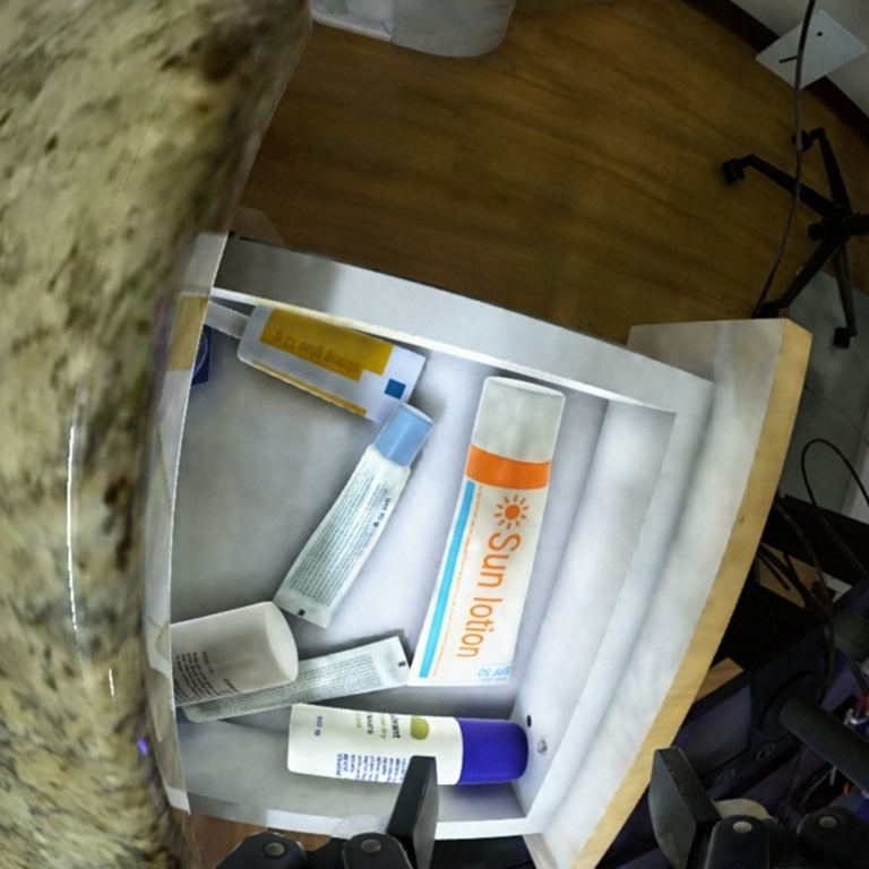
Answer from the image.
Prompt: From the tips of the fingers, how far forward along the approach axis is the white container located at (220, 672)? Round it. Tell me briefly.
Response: Still 4 centimeters.

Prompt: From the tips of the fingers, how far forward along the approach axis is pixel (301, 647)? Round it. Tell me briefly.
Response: Still 9 centimeters.

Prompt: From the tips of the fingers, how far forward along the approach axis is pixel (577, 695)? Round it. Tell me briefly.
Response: Still 8 centimeters.

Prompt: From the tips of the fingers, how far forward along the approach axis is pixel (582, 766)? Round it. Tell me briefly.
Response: Still 9 centimeters.

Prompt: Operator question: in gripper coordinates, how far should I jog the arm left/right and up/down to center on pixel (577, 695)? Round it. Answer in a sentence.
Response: The in-plane displacement from the gripper axis to pixel (577, 695) amounts to 2 centimeters to the right and 1 centimeter down.

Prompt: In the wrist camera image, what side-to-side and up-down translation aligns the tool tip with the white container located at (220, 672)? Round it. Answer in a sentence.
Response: 13 centimeters to the left and 0 centimeters up should do it.

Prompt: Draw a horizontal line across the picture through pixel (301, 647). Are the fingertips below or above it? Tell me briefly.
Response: The fingertips appear below pixel (301, 647) in the picture.

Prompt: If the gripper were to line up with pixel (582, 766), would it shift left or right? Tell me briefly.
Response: Right!

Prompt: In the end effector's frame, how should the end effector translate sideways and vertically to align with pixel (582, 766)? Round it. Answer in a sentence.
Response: The sideways and vertical offset from the gripper's axis to pixel (582, 766) is 3 centimeters to the right and 6 centimeters down.

